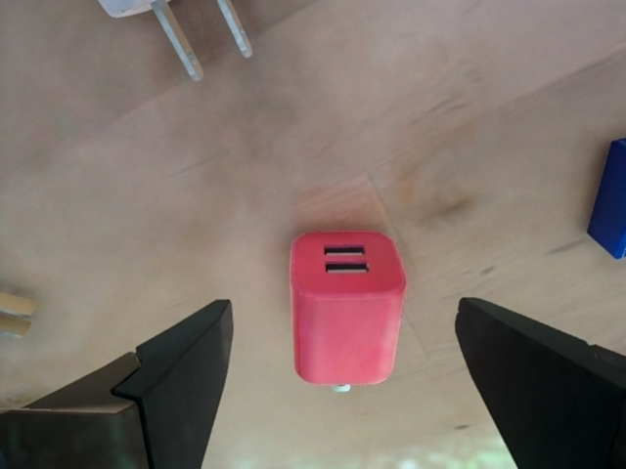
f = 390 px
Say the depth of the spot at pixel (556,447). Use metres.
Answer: 0.070 m
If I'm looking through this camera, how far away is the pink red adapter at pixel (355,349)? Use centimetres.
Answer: 11.5 cm
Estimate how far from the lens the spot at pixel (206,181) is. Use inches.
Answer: 4.8 in
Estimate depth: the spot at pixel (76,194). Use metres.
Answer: 0.123 m
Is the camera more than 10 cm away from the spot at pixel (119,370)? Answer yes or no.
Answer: No
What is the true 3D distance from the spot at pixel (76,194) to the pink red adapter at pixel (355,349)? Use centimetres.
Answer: 9.8 cm
